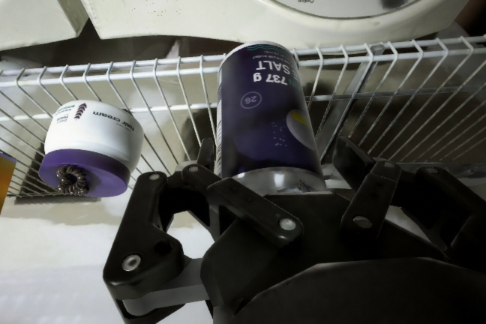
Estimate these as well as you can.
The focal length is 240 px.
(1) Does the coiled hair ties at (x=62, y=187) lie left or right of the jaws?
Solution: left
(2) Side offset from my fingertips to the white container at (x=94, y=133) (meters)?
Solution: left 0.174
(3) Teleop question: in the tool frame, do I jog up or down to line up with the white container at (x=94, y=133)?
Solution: down
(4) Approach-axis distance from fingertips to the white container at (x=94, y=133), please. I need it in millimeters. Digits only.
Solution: 80
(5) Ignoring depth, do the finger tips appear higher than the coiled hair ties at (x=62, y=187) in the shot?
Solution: yes
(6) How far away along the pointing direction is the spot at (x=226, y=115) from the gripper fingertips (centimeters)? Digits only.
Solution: 2.7
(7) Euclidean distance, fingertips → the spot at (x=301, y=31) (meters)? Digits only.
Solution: 0.298
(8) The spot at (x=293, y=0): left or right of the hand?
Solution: right
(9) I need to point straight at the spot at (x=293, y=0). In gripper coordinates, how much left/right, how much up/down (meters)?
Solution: right 0.075, up 0.108
